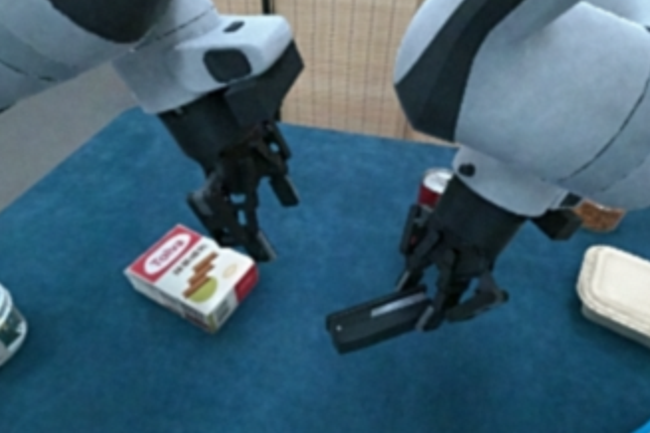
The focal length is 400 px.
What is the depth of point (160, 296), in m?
0.56
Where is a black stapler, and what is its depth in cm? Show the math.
Location: (376, 324)
Endpoints: (374, 300), (387, 339)
Apparent size = √((387 - 374)² + (339 - 300)²) = 41 px
Physical size ≈ 4.1 cm
Depth = focal length · physical size / apparent size = 400 · 4.1 / 41 = 40.0 cm
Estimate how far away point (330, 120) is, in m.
1.60
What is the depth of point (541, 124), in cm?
20.4
